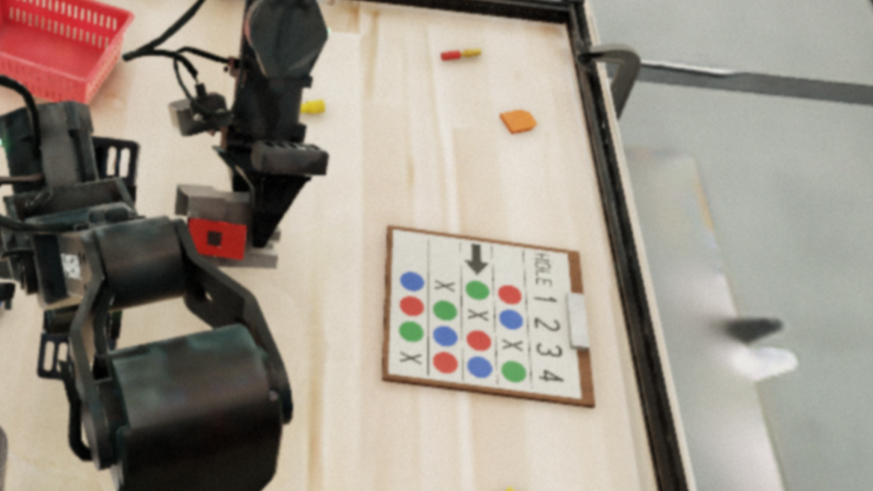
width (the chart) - 18.3 cm
